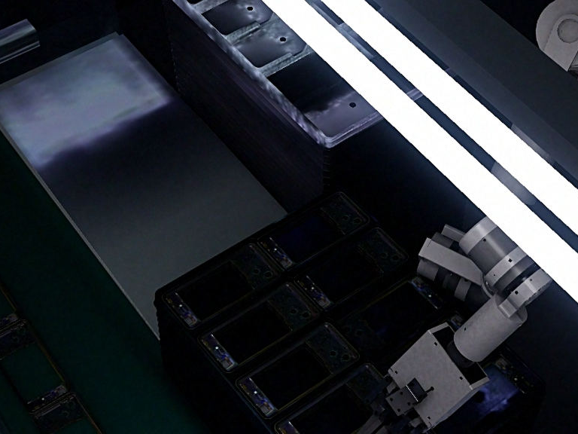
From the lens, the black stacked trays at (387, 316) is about six feet away.
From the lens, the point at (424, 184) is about seven feet away.
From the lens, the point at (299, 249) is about six feet away.
